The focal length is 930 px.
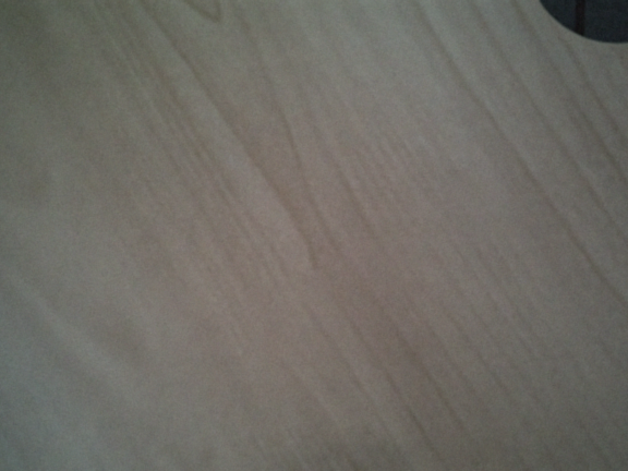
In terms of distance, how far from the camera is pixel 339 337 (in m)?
0.243

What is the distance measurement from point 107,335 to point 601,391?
0.130 meters

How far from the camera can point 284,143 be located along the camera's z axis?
0.247 meters

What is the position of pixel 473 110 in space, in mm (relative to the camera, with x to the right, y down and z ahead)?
(43, -33, 249)

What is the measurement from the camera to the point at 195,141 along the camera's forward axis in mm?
246

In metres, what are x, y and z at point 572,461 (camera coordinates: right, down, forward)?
(0.068, 0.059, 0.243)

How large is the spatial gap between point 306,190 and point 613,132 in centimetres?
8.4

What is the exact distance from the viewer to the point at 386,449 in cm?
24.1

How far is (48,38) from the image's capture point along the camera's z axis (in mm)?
247

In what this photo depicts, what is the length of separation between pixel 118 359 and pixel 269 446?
4.5 centimetres

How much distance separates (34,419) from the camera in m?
0.239

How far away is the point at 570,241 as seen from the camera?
0.811 feet

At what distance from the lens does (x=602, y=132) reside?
250 mm

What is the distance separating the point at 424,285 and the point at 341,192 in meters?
0.033

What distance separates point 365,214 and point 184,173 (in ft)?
0.160

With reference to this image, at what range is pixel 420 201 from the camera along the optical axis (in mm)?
247

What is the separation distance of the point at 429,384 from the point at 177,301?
0.069m

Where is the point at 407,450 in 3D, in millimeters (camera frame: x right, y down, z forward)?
(24, 56, 241)
